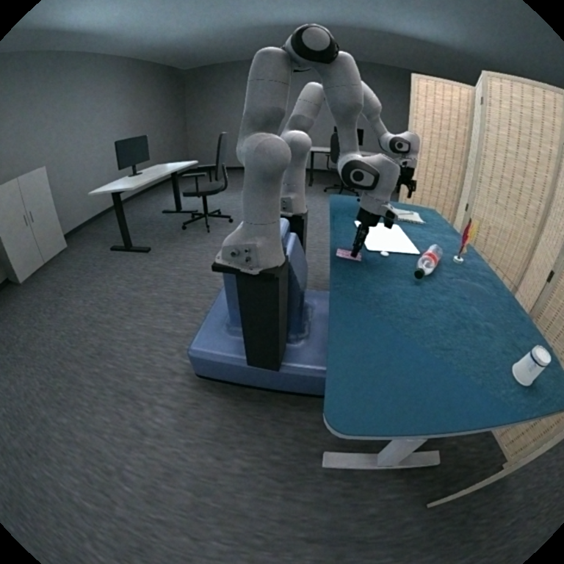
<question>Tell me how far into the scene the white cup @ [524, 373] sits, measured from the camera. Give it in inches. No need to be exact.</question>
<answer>Roughly 15 inches from the viewpoint.</answer>
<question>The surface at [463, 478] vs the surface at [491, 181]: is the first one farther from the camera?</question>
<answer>no</answer>
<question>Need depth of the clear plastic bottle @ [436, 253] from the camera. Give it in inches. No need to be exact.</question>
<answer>It's about 31 inches away.</answer>
